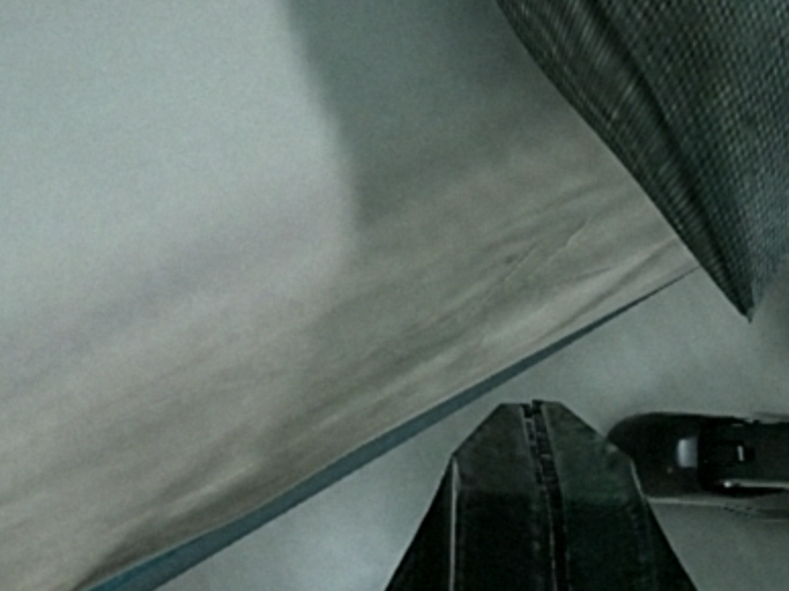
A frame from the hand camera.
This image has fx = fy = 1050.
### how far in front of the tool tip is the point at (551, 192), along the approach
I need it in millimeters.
158 millimeters.

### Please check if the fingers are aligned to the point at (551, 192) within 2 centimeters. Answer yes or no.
No.

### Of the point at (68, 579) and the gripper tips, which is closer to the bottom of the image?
The point at (68, 579).

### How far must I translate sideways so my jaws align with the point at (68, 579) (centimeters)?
12.9 centimeters left.

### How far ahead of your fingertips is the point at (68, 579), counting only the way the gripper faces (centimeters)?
11.2 centimeters.

